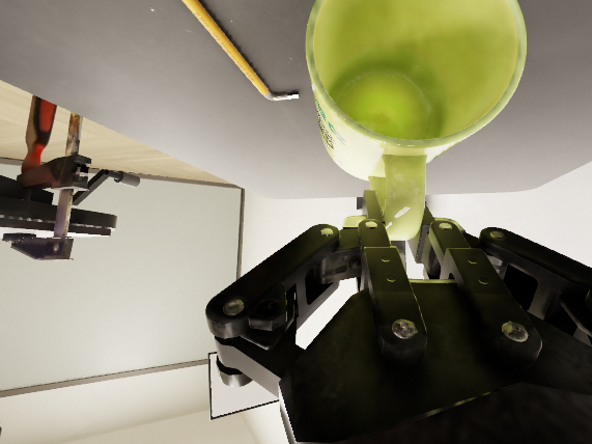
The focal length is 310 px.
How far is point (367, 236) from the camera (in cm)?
12.0
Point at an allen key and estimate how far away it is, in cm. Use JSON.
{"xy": [217, 33], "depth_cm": 22.0}
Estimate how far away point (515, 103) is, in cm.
32.9
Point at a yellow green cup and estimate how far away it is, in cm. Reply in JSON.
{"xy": [435, 80], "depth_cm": 19.7}
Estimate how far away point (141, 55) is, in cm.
25.7
